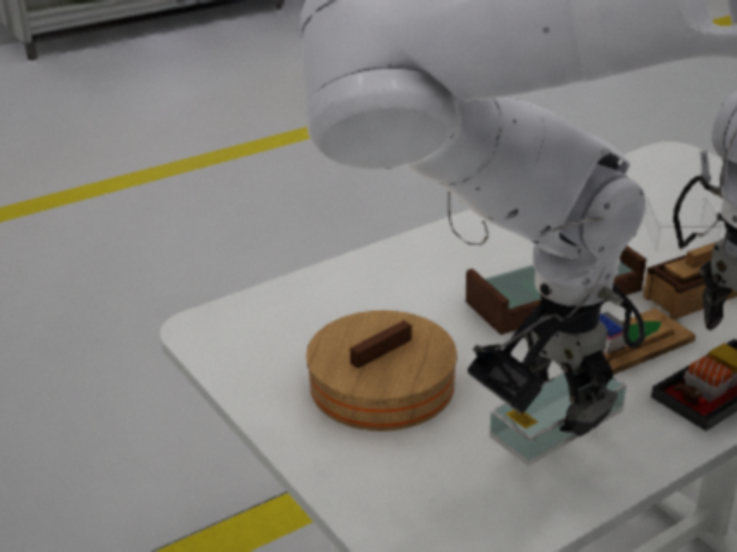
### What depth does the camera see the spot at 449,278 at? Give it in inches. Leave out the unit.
55.9

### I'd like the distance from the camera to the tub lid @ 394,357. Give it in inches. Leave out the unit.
46.7

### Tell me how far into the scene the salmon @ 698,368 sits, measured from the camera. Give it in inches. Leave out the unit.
45.7

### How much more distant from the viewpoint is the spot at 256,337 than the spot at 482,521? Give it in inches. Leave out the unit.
11.2

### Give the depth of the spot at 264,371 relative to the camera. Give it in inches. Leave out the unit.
49.1

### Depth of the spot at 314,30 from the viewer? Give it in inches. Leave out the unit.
26.9

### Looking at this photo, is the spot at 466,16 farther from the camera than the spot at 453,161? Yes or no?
no

